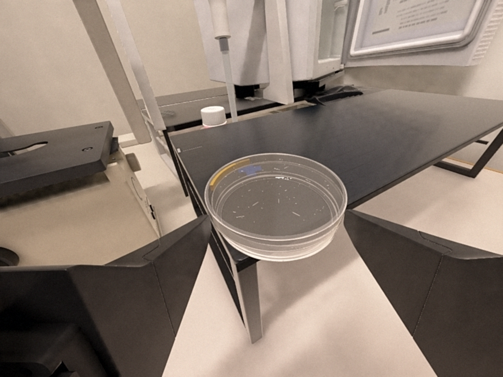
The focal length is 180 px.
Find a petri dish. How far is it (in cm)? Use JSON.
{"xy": [317, 246], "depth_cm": 9.6}
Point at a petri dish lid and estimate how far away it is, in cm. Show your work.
Location: (249, 212)
Endpoints: (205, 202), (347, 202)
Span in pixels = 347 − 205 = 142 px
Actual span ≈ 8.4 cm
Distance from the camera = focal length × actual span ÷ span in pixels = 180 × 8.4 ÷ 142 = 10.6 cm
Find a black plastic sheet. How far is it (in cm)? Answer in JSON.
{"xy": [322, 99], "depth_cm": 38.4}
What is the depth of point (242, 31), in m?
0.402
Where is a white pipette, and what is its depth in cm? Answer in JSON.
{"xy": [220, 8], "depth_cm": 26.1}
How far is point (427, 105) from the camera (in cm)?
32.7
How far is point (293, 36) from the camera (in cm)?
35.9
